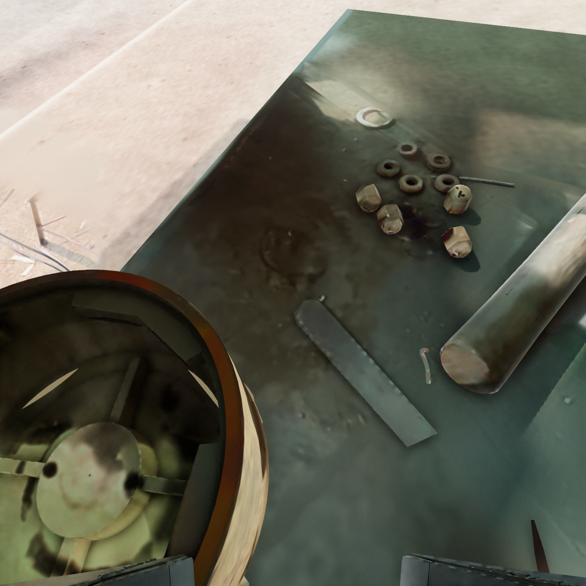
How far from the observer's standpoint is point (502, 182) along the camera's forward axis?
316 millimetres

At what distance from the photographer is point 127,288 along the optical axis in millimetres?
142

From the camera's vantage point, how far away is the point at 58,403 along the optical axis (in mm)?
173

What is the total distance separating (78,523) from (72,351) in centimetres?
7.2

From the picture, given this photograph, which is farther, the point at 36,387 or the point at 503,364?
the point at 503,364

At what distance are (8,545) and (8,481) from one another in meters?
0.024

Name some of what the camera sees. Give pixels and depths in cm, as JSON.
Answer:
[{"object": "brown wooden handle", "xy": [474, 356], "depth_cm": 19.8}, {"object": "cap nut", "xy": [389, 223], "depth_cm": 28.3}, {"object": "grey blade", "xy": [338, 335], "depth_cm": 24.8}]

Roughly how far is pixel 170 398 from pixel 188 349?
56mm

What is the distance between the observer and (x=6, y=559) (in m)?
0.140

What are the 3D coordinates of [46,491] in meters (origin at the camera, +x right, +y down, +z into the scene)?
(-0.093, 0.075, 0.140)

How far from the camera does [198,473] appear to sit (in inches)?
4.13

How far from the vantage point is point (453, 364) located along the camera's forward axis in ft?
0.711

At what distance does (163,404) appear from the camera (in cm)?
16.9

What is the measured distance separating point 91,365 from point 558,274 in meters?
0.265

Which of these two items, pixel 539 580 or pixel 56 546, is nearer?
pixel 539 580

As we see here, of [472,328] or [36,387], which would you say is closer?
[36,387]

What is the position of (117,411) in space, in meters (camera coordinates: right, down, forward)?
(-0.075, 0.051, 0.158)

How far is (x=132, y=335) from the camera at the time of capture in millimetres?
169
